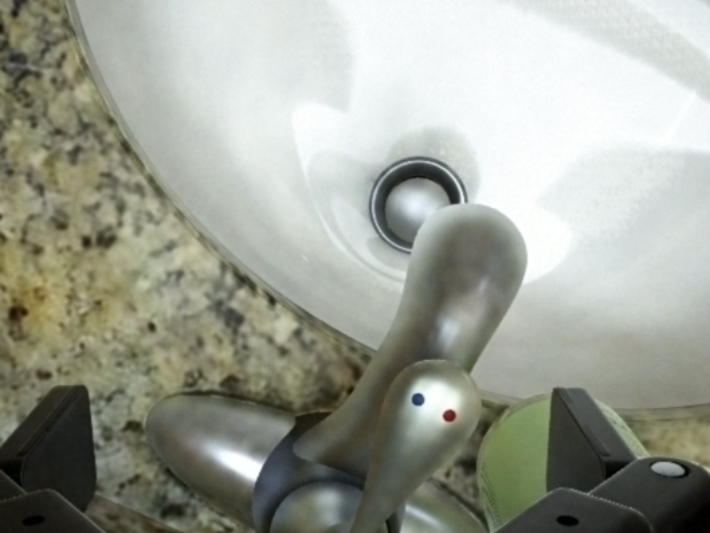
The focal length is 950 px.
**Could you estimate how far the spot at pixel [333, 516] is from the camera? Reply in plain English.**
The distance between the lens and the spot at pixel [333, 516] is 317 millimeters.

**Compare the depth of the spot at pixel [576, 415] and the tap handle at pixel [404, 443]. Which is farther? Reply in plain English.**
Comparing the tap handle at pixel [404, 443] and the spot at pixel [576, 415], the more distant object is the tap handle at pixel [404, 443].

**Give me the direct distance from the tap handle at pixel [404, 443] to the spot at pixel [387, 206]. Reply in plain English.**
The actual distance between the tap handle at pixel [404, 443] and the spot at pixel [387, 206] is close to 275 millimeters.

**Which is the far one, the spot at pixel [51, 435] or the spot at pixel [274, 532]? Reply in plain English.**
Between the spot at pixel [51, 435] and the spot at pixel [274, 532], the one lying at greater depth is the spot at pixel [274, 532].

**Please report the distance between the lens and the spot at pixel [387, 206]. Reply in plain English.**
The range from the camera to the spot at pixel [387, 206] is 534 millimeters.

